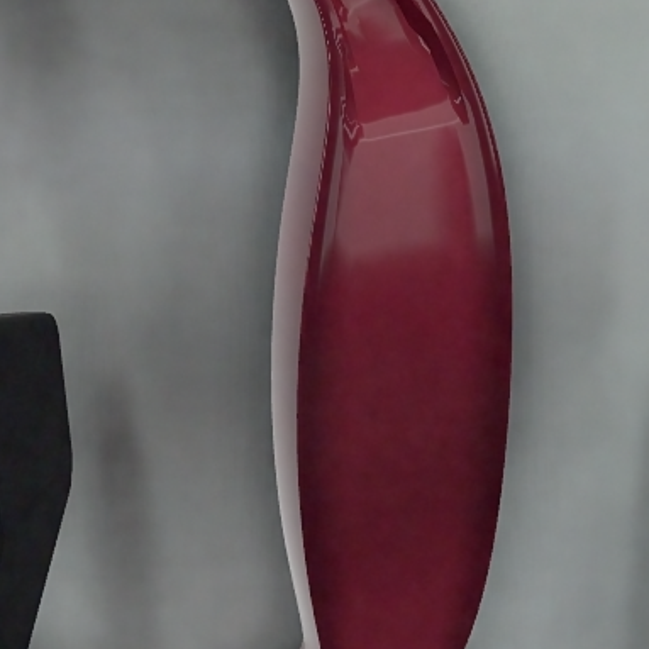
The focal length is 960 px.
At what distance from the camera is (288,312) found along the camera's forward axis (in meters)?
0.07

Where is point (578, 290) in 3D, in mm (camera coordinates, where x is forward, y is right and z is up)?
(88, 24, 3)

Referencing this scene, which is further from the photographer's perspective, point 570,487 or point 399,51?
point 570,487

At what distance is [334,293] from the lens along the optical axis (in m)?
0.07

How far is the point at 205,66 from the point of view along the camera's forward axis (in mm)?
81

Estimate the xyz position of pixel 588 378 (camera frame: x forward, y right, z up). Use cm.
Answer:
(9.2, 2.5, -0.5)

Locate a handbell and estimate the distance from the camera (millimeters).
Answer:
(385,260), 72 millimeters

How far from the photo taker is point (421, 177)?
0.228ft

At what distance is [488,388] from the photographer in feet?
0.26

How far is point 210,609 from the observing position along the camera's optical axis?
10.4cm

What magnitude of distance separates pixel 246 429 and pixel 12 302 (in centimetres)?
2.5

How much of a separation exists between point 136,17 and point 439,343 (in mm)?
37

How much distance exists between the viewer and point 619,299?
8.9cm

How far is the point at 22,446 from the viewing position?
0.215 ft

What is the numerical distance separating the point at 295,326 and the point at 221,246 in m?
0.02

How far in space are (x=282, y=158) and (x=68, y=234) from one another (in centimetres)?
2.1

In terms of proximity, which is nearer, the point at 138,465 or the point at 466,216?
the point at 466,216
